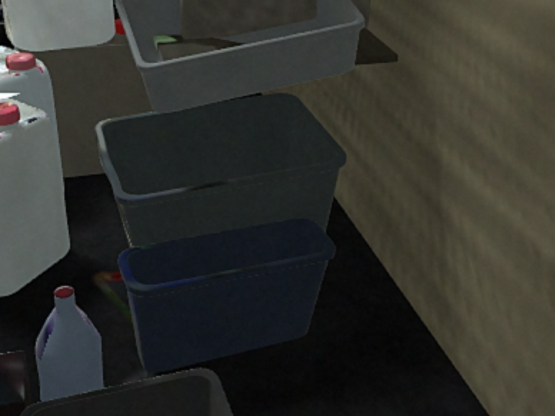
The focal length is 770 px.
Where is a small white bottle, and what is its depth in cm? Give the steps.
Location: (79, 365)
Endpoints: (36, 344), (101, 341)
Apparent span = √((101 − 36)² + (344 − 341)²) = 65 px
Physical span ≈ 11.5 cm
Depth = focal length × physical span / apparent span = 770 × 11.5 / 65 = 136.2 cm
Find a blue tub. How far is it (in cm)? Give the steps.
Location: (288, 260)
Endpoints: (131, 313), (325, 269)
Apparent span = √((325 − 131)² + (313 − 269)²) = 199 px
Physical span ≈ 39.7 cm
Depth = focal length × physical span / apparent span = 770 × 39.7 / 199 = 153.6 cm
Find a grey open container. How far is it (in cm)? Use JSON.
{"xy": [232, 75], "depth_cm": 152.5}
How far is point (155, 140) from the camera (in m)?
1.85
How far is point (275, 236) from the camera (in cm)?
164.3
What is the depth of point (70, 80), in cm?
205.5
